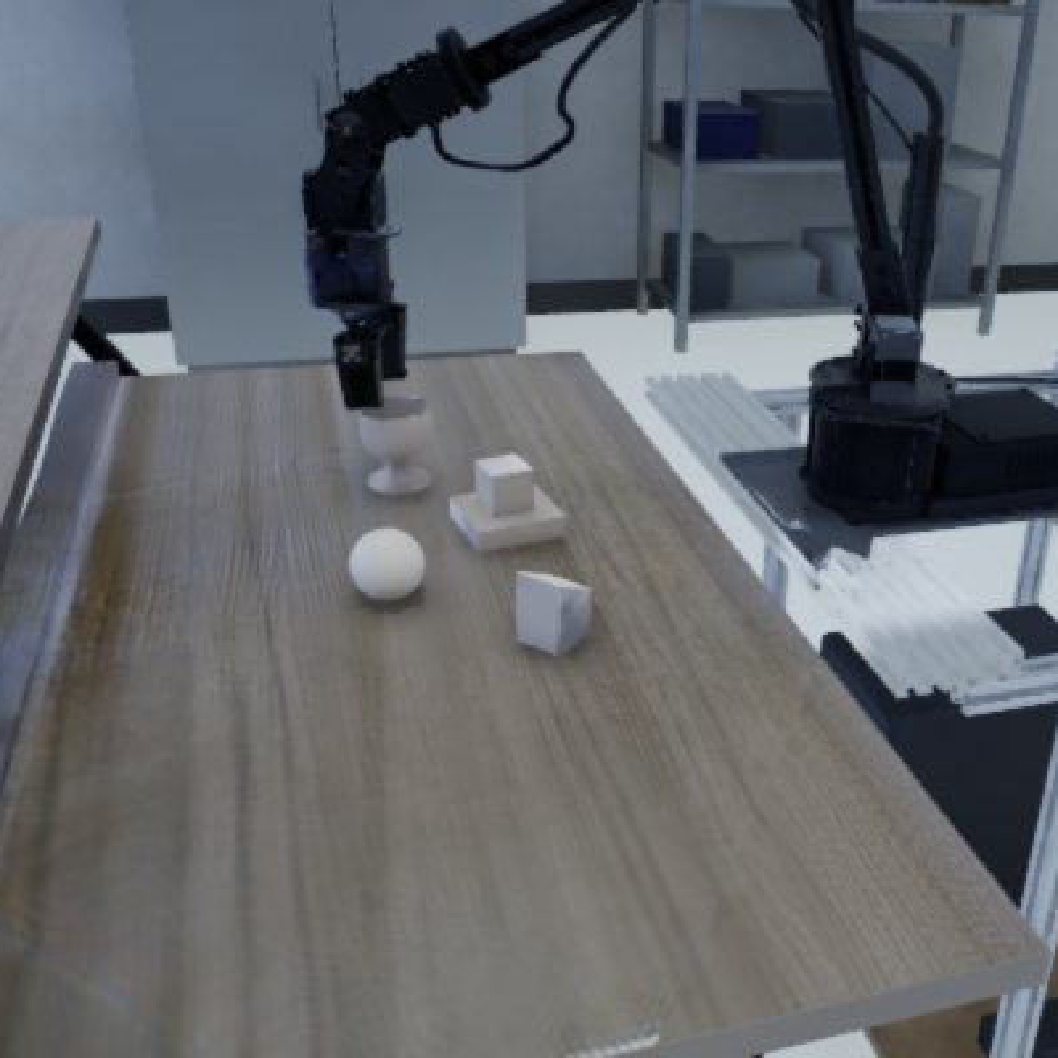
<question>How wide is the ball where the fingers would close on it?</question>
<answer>~40 mm.</answer>
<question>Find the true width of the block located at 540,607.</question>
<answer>~40 mm.</answer>
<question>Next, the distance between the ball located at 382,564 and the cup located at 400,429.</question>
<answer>~161 mm.</answer>
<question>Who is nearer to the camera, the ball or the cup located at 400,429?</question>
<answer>The ball.</answer>
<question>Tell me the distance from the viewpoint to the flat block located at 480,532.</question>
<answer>~772 mm.</answer>
